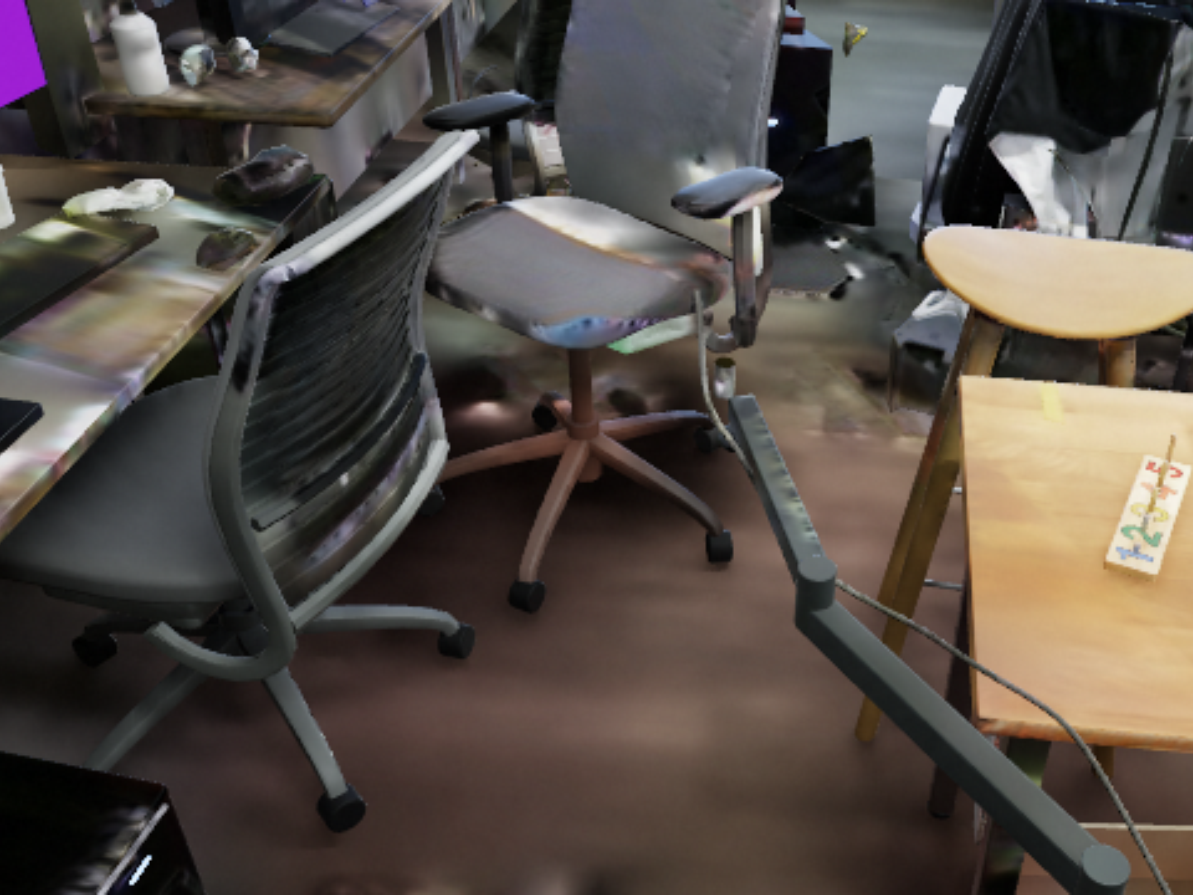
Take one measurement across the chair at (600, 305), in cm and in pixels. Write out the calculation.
Actual size ≈ 56.2 cm
Edge pixels: (449, 304), (764, 308)
Size in pixels = √((764 - 449)² + (308 - 304)²) = 315 px
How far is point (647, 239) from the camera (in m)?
2.368
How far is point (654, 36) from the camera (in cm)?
230.7
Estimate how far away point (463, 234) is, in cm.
229.2
